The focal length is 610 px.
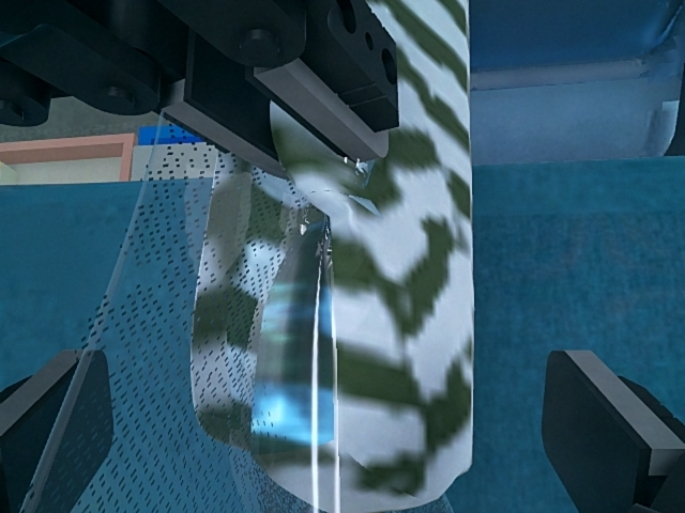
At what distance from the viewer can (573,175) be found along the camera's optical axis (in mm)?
389

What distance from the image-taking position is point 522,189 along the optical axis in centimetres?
39.1

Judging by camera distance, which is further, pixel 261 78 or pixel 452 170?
pixel 452 170

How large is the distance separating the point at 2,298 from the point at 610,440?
42.3cm

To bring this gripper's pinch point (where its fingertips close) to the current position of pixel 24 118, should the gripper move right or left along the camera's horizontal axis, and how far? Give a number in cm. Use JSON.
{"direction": "left", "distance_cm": 4.8}

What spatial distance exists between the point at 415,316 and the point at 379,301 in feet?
0.043

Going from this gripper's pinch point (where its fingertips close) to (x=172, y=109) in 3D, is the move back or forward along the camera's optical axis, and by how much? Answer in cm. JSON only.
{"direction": "back", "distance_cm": 2.8}

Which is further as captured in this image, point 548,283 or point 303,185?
point 548,283

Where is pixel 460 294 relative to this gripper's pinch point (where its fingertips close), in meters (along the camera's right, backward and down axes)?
(0.031, -0.021, -0.017)

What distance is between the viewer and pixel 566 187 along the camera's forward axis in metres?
0.388

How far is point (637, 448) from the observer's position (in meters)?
0.083

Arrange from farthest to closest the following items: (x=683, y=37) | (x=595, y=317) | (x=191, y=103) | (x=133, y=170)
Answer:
(x=133, y=170) > (x=683, y=37) > (x=595, y=317) > (x=191, y=103)

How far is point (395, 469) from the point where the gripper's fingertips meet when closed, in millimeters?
22

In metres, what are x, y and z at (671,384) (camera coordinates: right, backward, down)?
(0.186, -0.347, 0.072)

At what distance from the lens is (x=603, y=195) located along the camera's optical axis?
15.09 inches

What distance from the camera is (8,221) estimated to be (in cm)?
43.3

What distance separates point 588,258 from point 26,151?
110.4cm

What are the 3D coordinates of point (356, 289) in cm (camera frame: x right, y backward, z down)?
(0.3, -11.7, 0.6)

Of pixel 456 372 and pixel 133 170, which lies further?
pixel 133 170

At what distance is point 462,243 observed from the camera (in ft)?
0.503

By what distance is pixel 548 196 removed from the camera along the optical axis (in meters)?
0.388

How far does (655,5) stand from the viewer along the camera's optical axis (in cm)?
49.0

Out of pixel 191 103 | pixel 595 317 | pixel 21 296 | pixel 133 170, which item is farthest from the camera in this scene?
pixel 133 170

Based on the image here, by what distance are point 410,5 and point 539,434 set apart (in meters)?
0.269

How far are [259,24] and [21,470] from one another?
7.0 cm

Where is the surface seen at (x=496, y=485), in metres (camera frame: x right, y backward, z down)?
(0.086, -0.344, 0.129)
